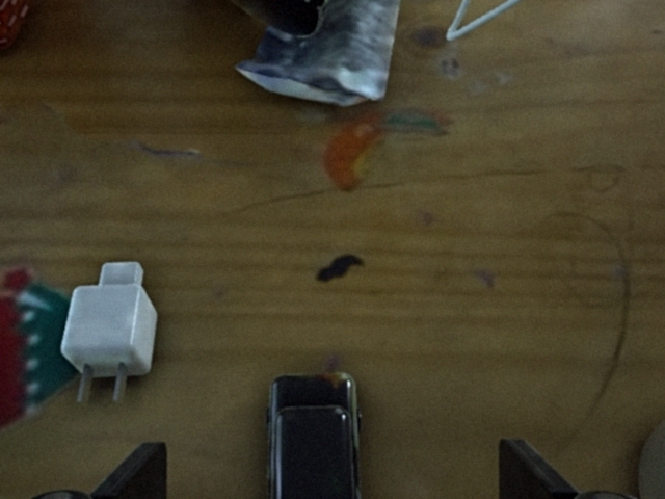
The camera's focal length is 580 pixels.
Query: Estimate how far from the lens pixel [455, 79] is. Give it in centimetres.
Result: around 31.8 cm
Query: please estimate depth for pixel [91, 79]
Give it in centimetres.
Result: around 31.8 cm
Query: How distant is pixel [4, 301] from pixel [455, 79] in centimetres?
Result: around 24.5 cm
Query: Could you estimate how far the charger at [100, 312] is from the camera in centimetres?
Result: around 21.3 cm
Query: What depth would a depth sensor at the camera report for the black toy car at [324, 439] in centimetres?
Result: around 19.0 cm
